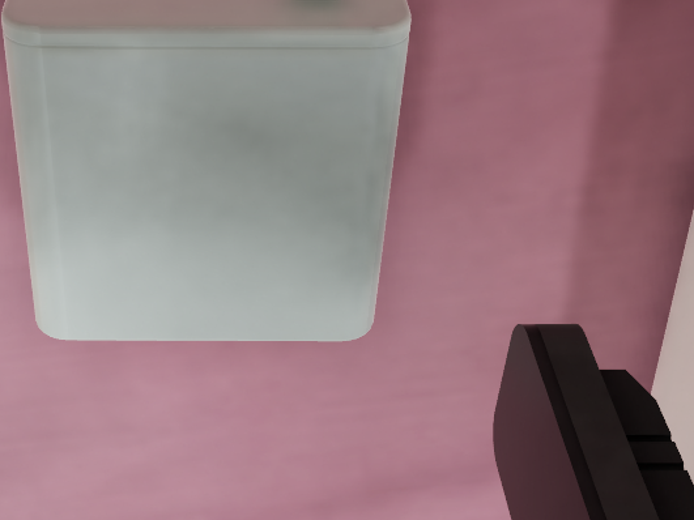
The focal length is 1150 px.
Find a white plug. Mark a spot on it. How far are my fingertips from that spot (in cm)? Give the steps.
Where the fingertips would meet: at (204, 367), depth ≈ 14.3 cm
White plug: at (148, 178), depth ≈ 15.0 cm
Ahead = object depth − fingertip depth = 15.0 − 14.3 = 0.7 cm
Right of the fingertips ≈ -0.7 cm
Down from the fingertips ≈ -2.4 cm
Straight-line distance = √(ahead² + right² + down²) = √(0.7² + (-0.7)² + (-2.4)²) = 2.6 cm
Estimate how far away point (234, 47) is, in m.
0.139
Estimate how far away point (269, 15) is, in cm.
14.0
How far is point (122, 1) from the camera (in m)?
0.142
